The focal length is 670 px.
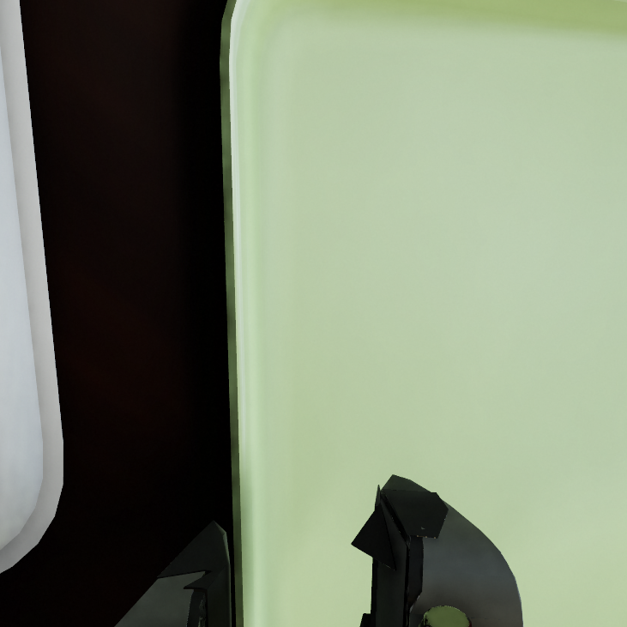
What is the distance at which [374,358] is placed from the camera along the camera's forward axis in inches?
8.16

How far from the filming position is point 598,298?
251 millimetres

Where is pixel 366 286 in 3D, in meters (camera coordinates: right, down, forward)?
(0.016, -0.008, 0.200)

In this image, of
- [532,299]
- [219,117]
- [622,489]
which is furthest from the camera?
[622,489]

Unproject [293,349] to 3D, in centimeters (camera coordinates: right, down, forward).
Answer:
(-0.6, 1.0, 19.3)

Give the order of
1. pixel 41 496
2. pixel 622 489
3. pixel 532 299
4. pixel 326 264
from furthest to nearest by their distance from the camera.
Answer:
pixel 622 489 > pixel 532 299 > pixel 326 264 > pixel 41 496

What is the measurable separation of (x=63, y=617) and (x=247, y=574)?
1.99 inches

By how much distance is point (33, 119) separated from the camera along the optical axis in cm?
15.1

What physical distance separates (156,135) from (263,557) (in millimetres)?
125

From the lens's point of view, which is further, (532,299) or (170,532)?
(532,299)

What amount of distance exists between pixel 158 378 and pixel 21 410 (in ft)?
0.15

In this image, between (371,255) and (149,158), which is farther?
(371,255)

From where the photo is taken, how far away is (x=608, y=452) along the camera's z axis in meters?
0.27

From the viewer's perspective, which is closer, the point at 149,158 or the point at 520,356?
the point at 149,158

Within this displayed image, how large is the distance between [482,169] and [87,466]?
0.480ft

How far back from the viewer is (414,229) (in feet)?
0.67

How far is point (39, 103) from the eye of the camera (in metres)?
0.15

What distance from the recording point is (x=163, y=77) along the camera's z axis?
0.16m

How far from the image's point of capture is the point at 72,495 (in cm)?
17.4

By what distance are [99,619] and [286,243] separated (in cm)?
11.7

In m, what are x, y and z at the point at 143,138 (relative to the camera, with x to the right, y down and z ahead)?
(-0.041, -0.043, 0.163)

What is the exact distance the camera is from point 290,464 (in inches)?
7.91

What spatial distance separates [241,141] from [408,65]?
0.203 ft
